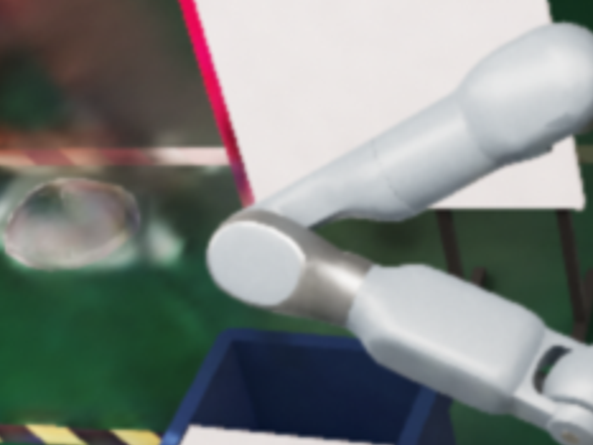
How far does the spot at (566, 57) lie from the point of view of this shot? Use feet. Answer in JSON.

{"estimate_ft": 6.6}

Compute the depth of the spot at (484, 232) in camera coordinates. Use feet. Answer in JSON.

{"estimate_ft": 12.8}

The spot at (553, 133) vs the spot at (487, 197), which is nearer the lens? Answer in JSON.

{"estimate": "spot at (553, 133)"}

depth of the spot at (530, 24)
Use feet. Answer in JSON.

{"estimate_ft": 10.6}

